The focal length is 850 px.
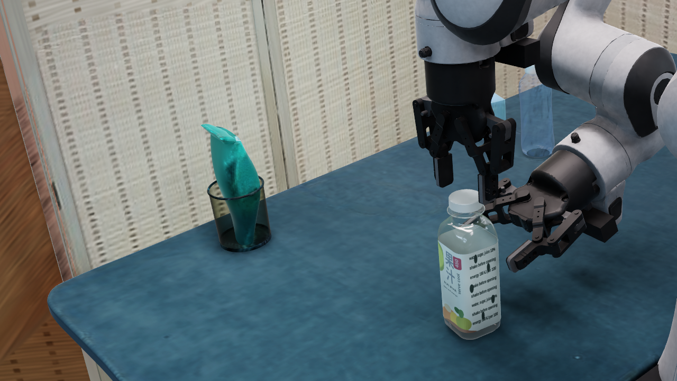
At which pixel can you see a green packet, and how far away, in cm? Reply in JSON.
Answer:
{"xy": [225, 144], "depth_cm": 125.4}

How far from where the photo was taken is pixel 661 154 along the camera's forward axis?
1435 mm

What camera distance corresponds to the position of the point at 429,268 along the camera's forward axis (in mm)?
1196

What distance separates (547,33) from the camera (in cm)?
105.8

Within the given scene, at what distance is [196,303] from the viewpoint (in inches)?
46.55

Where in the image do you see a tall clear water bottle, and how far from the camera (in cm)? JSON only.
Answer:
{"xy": [534, 143], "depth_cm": 146.3}

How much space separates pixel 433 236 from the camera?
50.14 inches

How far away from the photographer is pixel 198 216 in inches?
59.61

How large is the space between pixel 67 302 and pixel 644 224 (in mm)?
844

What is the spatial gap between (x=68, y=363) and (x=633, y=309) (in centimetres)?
90.0

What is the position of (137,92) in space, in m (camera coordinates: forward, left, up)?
(1.360, 0.323, 0.158)

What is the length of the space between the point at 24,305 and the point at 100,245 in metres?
0.156

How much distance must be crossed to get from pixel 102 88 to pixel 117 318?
368mm

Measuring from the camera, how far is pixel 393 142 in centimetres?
186.7

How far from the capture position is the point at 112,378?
3.523 feet

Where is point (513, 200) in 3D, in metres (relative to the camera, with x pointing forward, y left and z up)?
(1.042, -0.215, -0.012)

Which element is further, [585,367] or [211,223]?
[211,223]

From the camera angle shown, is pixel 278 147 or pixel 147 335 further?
pixel 278 147

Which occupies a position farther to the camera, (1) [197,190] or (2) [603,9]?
(1) [197,190]
